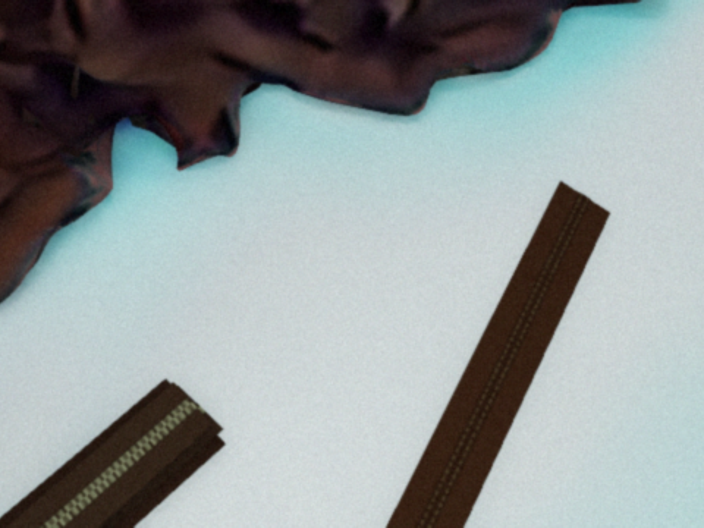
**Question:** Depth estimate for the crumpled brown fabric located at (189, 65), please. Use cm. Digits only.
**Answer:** 50.0

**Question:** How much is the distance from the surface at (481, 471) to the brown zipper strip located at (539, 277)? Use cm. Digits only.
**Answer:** 8.9

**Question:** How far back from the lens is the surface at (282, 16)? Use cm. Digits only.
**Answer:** 51.8

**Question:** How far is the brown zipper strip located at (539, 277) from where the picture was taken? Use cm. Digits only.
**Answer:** 48.3

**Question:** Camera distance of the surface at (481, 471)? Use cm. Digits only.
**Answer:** 44.0

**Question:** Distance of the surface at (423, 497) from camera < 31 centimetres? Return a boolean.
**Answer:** False

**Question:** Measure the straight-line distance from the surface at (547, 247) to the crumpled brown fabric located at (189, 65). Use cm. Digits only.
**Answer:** 17.1

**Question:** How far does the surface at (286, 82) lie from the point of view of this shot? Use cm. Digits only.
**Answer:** 52.7

